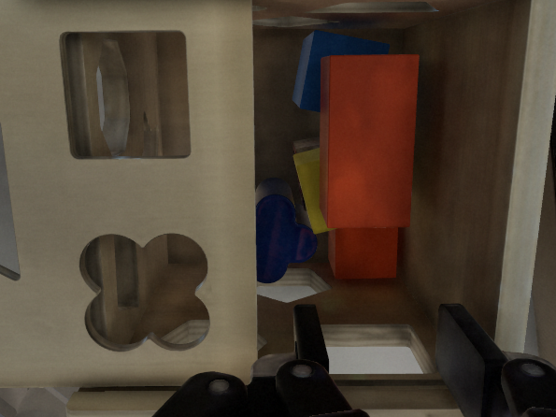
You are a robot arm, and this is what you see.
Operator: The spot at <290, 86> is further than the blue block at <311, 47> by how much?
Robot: 0.062 meters
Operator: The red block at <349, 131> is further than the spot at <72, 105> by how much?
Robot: 0.026 meters
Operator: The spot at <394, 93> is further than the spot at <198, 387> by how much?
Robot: 0.066 meters
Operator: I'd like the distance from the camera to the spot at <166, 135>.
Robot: 0.269 meters
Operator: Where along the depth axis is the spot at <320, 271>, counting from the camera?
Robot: 0.275 meters
